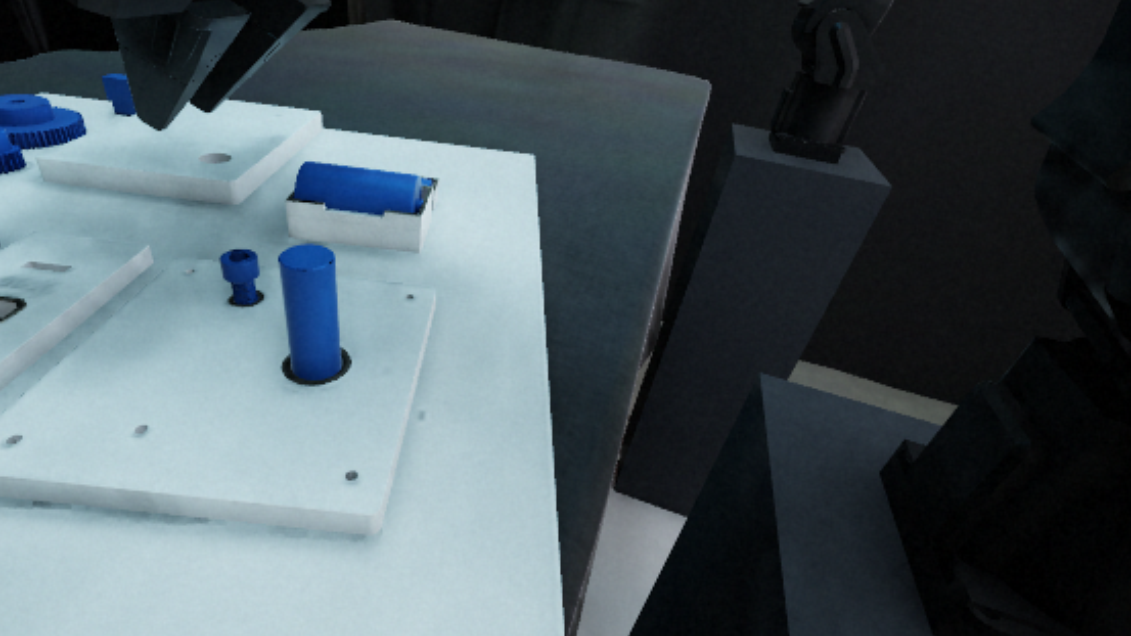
In the real world, how long is the blue upright peg at (311, 303)? Answer: 0.045 m
Let's figure out how wide the blue upright peg at (311, 303) is. Answer: 0.015 m
how far is the blue upright peg at (311, 303) from the thick blue cylinder at (318, 178) in real life Answer: 0.123 m
